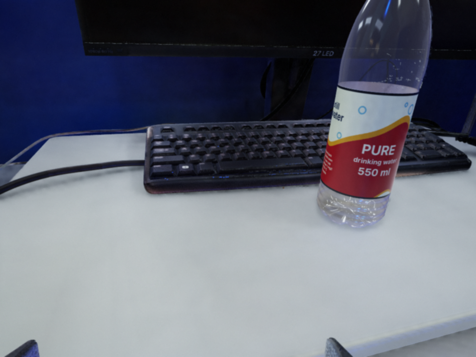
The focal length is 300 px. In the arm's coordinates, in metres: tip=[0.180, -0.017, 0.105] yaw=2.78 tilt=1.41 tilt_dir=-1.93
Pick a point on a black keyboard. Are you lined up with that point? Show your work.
Black keyboard: pixel (166, 165)
Where the gripper would land if it went straight down: below the image
Offset right in the image ≈ -0.058 m
Offset up in the image ≈ 0.254 m
Image right, in the arm's axes = (cos(yaw), sin(yaw)) = (cos(2.78), sin(2.78)) = (-0.935, 0.354)
Image up, in the arm's axes = (-sin(yaw), cos(yaw)) = (-0.354, -0.935)
Move = offset right × image right + offset up × image up = -0.058 × (-0.935, 0.354) + 0.254 × (-0.354, -0.935) = (-0.036, -0.258) m
New position = tip + move = (0.180, -0.017) + (-0.036, -0.258) = (0.144, -0.275) m
Distance to move = √((-0.036)² + (-0.258)²) = 0.260 m
Lined up (within 0.02 m)? 0.260 ≥ 0.02, so no
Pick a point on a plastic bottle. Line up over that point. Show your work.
Plastic bottle: pixel (388, 81)
Where the gripper would land if it went straight down: below the image
Offset right in the image ≈ 0.130 m
Offset up in the image ≈ 0.162 m
Image right, in the arm's axes = (cos(yaw), sin(yaw)) = (cos(2.78), sin(2.78)) = (-0.935, 0.354)
Image up, in the arm's axes = (-sin(yaw), cos(yaw)) = (-0.354, -0.935)
Move = offset right × image right + offset up × image up = 0.130 × (-0.935, 0.354) + 0.162 × (-0.354, -0.935) = (-0.179, -0.105) m
New position = tip + move = (0.180, -0.017) + (-0.179, -0.105) = (0.001, -0.122) m
Distance to move = √((-0.179)² + (-0.105)²) = 0.208 m
Lined up before the move (within 0.02 m)? 0.208 ≥ 0.02, so no
